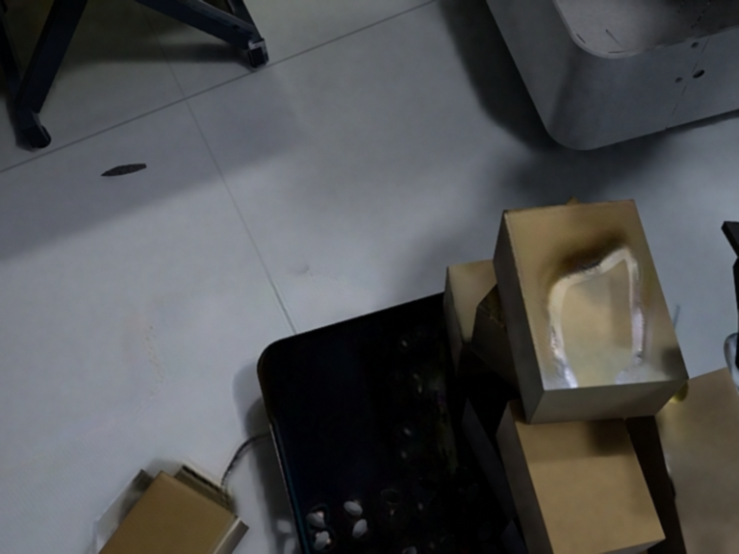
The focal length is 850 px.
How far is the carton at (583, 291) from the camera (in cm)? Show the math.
Physical size: about 17.4 cm
Endpoints: (565, 205), (611, 418)
Apparent size = sqrt((611 - 565)^2 + (418 - 205)^2) = 218 px
Depth = focal length * physical size / apparent size = 850 * 17.4 / 218 = 67.8 cm
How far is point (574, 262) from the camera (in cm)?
65.6
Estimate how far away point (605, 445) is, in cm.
68.7
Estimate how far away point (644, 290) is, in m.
0.64
